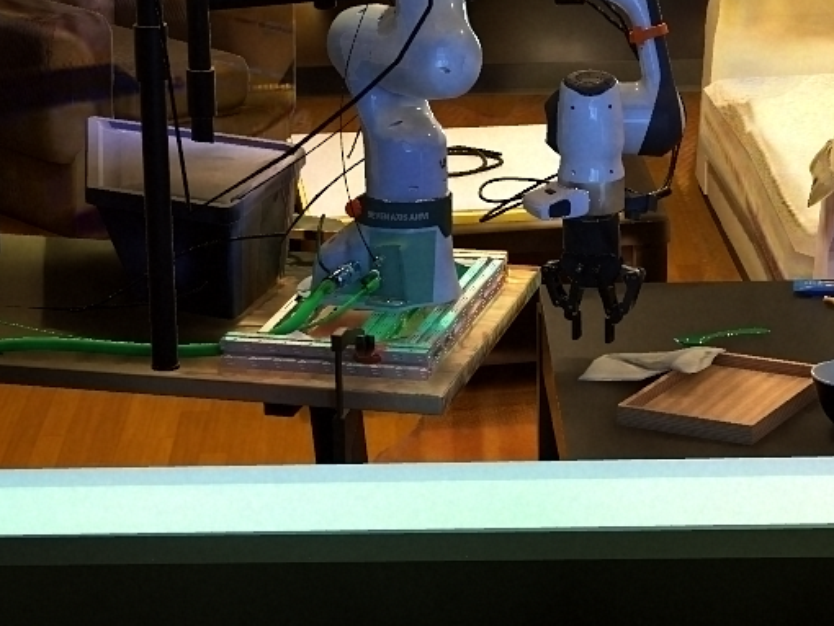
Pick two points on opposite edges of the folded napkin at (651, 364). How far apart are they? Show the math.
Real size ~ 17.4 cm
Endpoints: (585, 370), (712, 359)
Apparent size = sqrt((712 - 585)**2 + (370 - 359)**2) = 127 px
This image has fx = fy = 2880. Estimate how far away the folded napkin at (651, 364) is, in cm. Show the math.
Depth = focal length * real size / apparent size = 2880 * 17.4 / 127 = 394.6 cm
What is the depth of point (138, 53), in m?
3.60
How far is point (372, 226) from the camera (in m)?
3.84
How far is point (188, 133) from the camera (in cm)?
427.7
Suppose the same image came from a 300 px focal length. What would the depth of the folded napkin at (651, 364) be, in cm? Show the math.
Depth = focal length * real size / apparent size = 300 * 17.4 / 127 = 41.1 cm
